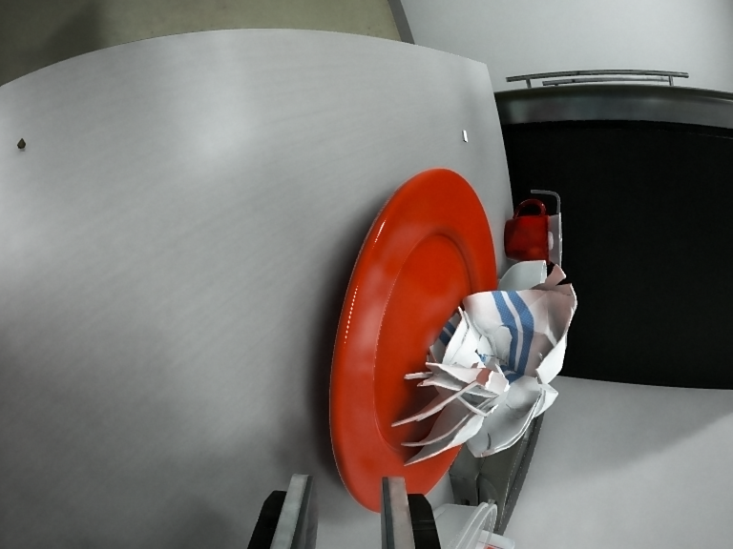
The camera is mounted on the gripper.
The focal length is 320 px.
<question>Could you figure out which of point column 113, row 279 and the grey tray at pixel column 493, row 487 is farther away? Answer in a sentence.</question>
<answer>The grey tray at pixel column 493, row 487 sits farther back.</answer>
<question>Depth order question: does point column 105, row 173 come after the red container at pixel column 532, row 231 going away from the camera?</question>
<answer>no</answer>
<question>Range to point column 634, row 277? Tell me briefly.</question>
<answer>516 millimeters, roughly.</answer>
<question>Camera-wise, the striped cloth at pixel column 511, row 339 or point column 595, row 287, which is closer? Answer in a sentence.</question>
<answer>The striped cloth at pixel column 511, row 339 is closer to the camera.</answer>
